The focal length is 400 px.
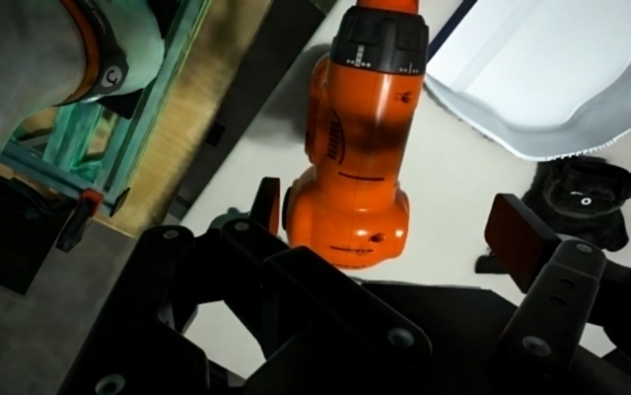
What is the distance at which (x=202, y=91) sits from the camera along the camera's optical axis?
0.57m

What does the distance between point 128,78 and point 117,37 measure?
60 mm

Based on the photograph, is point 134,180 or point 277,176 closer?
point 277,176

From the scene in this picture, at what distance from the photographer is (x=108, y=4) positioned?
0.41 m

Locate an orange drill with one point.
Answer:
[392, 40]

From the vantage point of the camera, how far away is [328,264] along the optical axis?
9.2 cm

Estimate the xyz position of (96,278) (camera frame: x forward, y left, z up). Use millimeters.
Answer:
(1633, 906, -336)

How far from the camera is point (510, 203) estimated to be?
146 millimetres

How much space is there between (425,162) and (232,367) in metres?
0.43

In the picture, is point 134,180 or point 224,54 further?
point 134,180

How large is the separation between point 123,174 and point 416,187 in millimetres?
419

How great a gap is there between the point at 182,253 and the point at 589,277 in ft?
0.33

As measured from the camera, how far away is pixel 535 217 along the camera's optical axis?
13.6 cm

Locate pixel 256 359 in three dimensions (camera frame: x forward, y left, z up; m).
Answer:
(0.605, 0.090, -0.248)

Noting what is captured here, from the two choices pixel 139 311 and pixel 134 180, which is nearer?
pixel 139 311

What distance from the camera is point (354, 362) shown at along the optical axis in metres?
0.07

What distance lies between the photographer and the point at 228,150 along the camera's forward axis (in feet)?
4.53

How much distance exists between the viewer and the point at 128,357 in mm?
70
